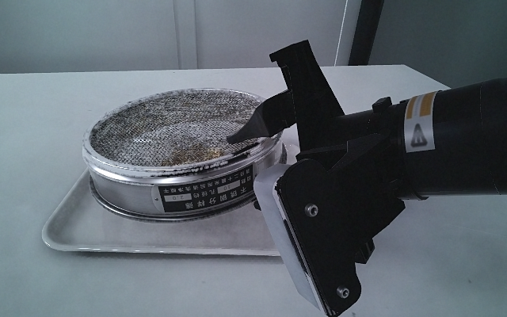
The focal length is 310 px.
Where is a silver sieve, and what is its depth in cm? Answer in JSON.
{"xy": [234, 179], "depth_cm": 25.1}
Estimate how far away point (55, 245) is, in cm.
26.4
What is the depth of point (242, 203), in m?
0.264
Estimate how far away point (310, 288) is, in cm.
14.8
